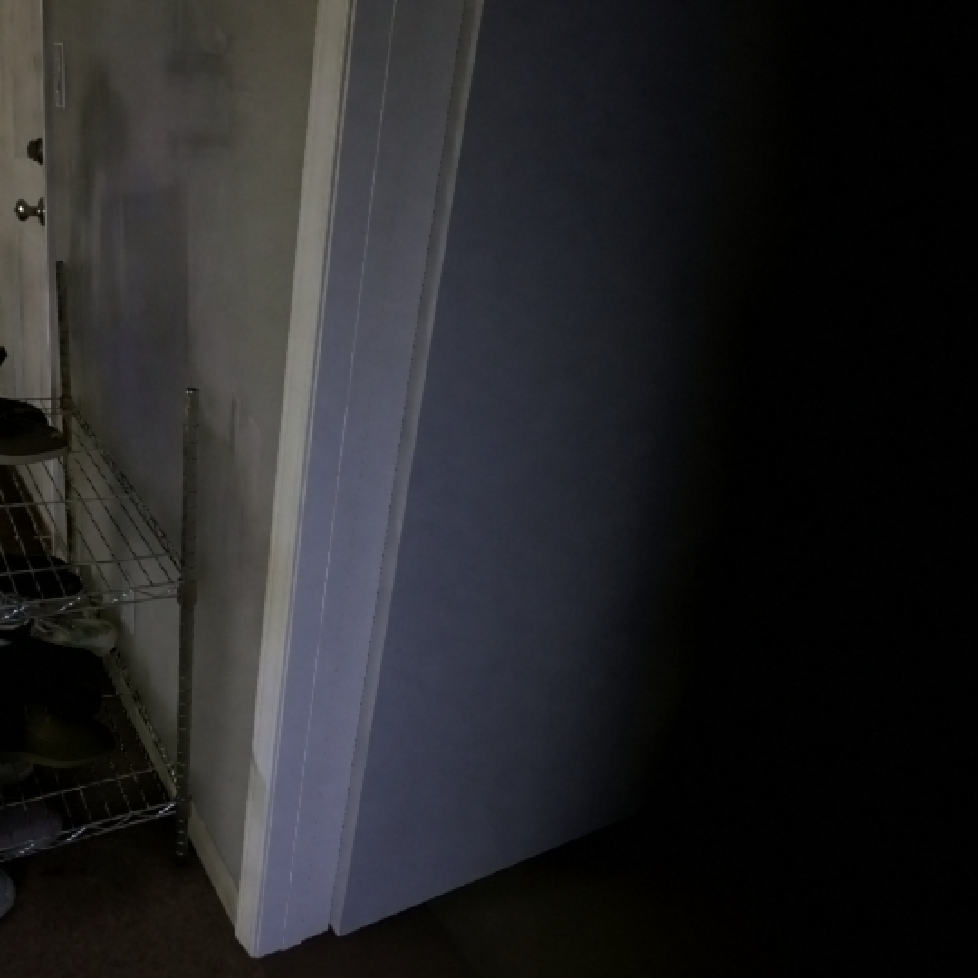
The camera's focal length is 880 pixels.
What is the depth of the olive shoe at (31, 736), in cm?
150.9
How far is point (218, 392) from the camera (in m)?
1.31
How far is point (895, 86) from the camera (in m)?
1.68
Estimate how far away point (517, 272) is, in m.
1.09
